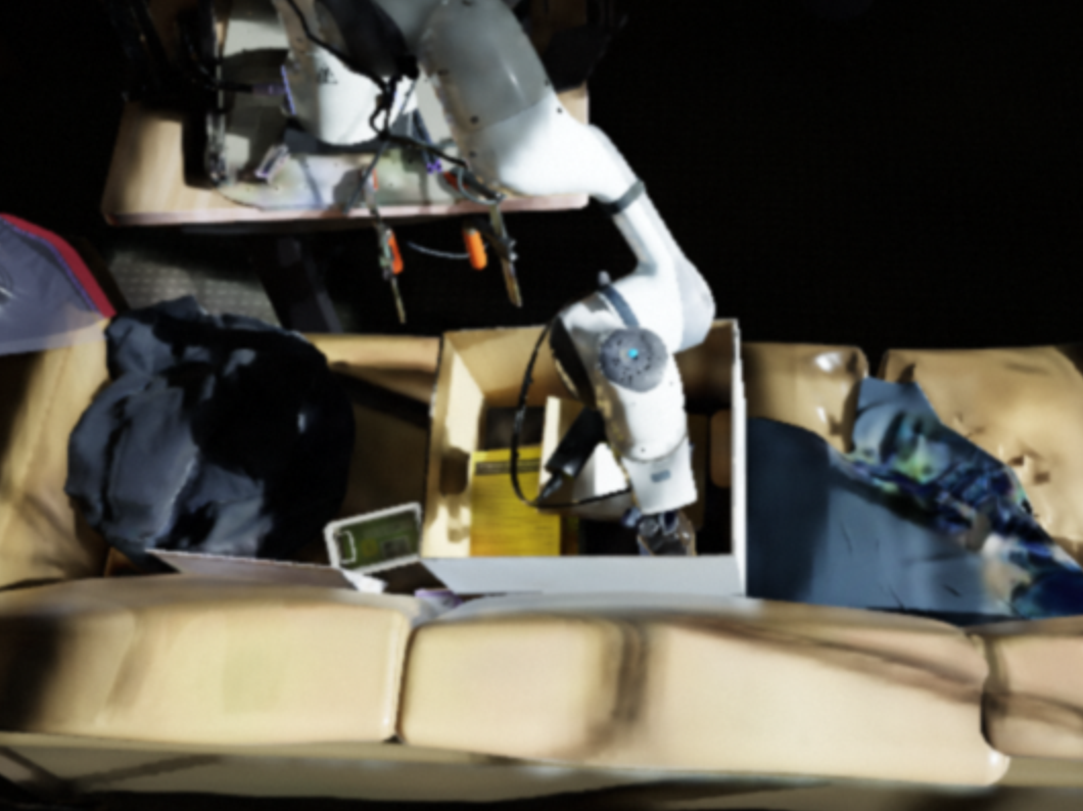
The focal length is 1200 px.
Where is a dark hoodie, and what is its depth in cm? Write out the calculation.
Location: (254, 415)
Edge pixels: (86, 406), (347, 490)
Size in the image = sqrt((347 - 86)**2 + (490 - 406)**2) = 274 px
Real size ~ 39.1 cm
Distance from the camera = focal length * real size / size in the image = 1200 * 39.1 / 274 = 171.2 cm
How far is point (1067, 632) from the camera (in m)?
1.212
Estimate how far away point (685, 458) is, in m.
1.279
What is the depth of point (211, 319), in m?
1.796
